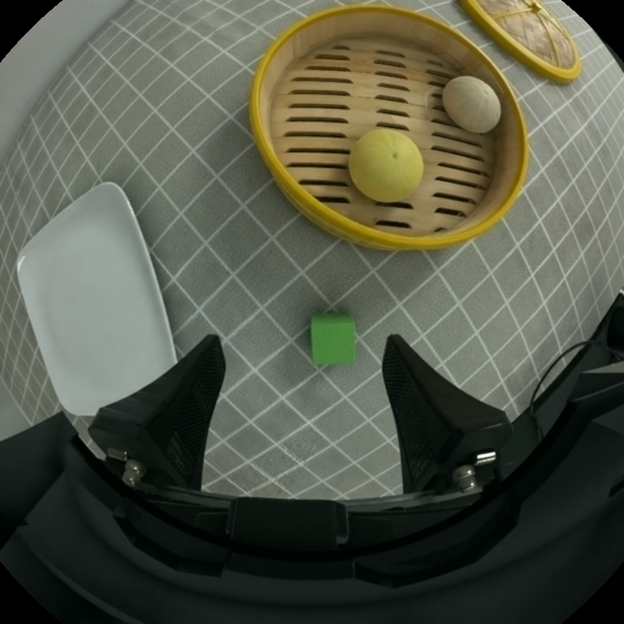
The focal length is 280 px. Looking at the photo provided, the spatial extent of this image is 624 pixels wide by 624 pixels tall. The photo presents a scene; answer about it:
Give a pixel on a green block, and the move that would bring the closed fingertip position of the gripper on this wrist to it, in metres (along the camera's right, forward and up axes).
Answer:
[326, 346], offset (0.015, 0.081, -0.008)

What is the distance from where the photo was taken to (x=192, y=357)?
10.5 cm

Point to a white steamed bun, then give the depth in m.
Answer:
(484, 106), 0.140 m

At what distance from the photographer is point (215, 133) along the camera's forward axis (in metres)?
0.206

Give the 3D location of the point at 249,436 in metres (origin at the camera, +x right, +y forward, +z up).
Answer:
(-0.067, 0.273, -0.135)

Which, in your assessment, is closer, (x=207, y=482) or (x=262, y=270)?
(x=262, y=270)

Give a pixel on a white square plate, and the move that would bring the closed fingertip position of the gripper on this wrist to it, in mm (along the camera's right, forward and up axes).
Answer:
(110, 285), offset (-204, 101, 46)

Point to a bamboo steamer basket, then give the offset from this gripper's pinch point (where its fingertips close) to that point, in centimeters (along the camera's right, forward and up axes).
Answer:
[433,51], offset (11.7, 2.5, 26.0)

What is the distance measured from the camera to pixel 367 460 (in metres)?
0.277

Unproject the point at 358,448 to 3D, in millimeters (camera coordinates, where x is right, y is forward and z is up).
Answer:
(51, 273, -149)

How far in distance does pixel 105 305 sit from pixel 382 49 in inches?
14.63

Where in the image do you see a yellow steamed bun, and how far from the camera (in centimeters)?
(387, 160), 15.3 centimeters

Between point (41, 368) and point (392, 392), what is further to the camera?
point (41, 368)

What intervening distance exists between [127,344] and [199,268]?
12.0 cm

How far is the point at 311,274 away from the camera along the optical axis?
233 mm

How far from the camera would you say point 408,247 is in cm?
16.9

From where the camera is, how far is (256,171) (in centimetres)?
21.4

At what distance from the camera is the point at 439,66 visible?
0.162m

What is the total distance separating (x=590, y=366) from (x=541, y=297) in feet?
0.575

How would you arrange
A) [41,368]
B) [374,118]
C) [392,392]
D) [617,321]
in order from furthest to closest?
[41,368] → [617,321] → [374,118] → [392,392]

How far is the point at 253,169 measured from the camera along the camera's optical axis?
0.214m

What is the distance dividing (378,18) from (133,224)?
0.287 metres
